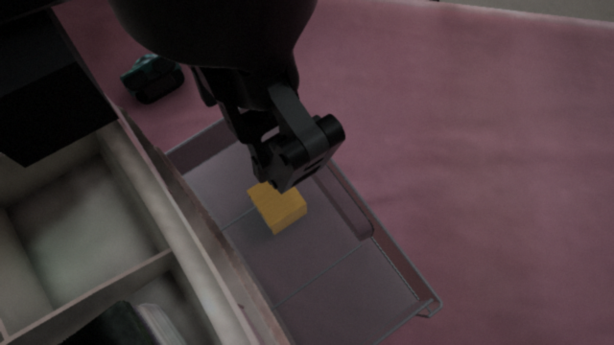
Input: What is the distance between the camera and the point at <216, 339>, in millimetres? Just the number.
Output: 144
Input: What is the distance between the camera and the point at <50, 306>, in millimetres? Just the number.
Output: 158
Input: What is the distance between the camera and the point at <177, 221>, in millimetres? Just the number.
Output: 148
